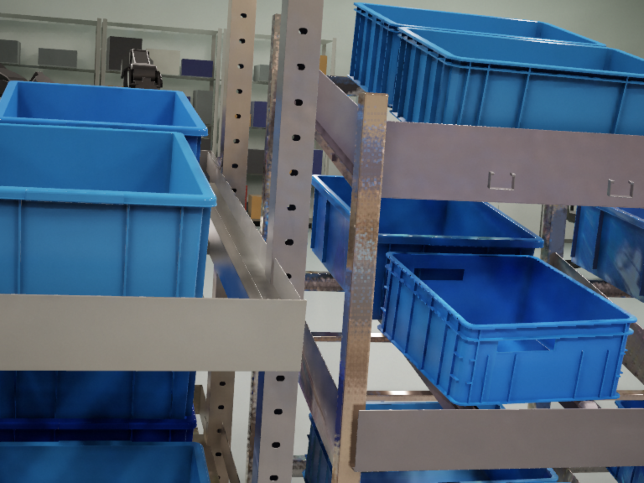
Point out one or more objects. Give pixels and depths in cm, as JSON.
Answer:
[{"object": "crate", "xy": [565, 356], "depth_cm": 168.8}]

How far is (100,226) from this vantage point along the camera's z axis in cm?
134.0

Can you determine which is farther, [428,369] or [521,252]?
[521,252]

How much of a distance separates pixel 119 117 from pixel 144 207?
3.049 ft

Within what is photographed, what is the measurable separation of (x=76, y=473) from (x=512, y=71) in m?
0.960

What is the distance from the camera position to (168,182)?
70.45 inches

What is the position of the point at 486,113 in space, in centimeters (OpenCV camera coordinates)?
(24.8, -19.3, 159.0)

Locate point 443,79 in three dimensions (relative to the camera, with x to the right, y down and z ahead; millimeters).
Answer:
(181, -242, 1575)

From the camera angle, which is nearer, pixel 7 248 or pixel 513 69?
pixel 7 248

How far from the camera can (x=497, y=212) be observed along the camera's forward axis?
219.9 cm

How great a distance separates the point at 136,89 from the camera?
2219mm

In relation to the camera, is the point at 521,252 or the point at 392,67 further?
the point at 521,252

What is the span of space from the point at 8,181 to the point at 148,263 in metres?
0.482

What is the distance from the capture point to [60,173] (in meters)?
1.749

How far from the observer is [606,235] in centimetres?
238.7

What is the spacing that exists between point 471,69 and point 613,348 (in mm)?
520

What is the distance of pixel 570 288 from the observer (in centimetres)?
187.9

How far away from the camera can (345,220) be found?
2127 mm
